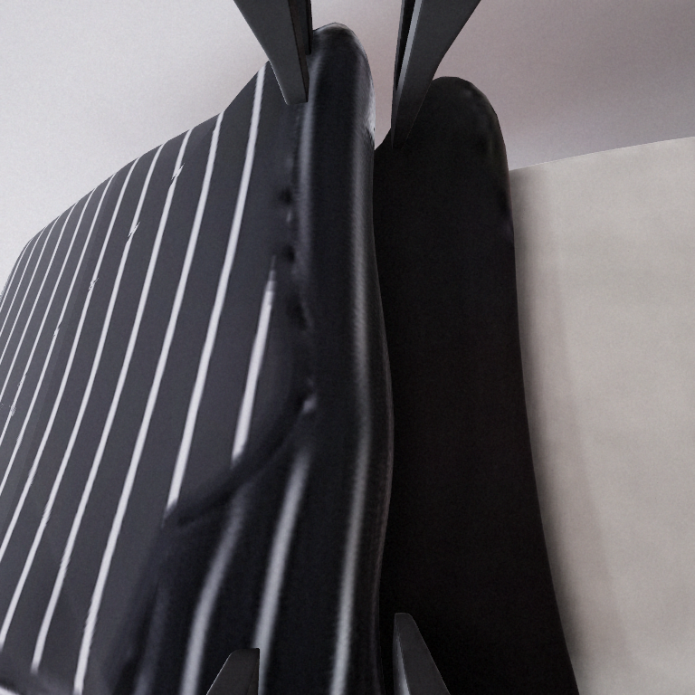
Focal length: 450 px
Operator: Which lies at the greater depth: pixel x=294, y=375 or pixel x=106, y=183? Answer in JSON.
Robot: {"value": "pixel x=106, y=183"}
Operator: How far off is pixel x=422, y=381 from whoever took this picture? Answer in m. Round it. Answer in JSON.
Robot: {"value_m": 0.11}
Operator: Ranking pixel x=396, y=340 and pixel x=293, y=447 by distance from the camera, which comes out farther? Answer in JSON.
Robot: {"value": "pixel x=396, y=340"}
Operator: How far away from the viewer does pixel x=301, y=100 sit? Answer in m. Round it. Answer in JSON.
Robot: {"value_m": 0.12}
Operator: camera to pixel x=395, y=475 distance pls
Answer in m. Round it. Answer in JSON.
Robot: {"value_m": 0.11}
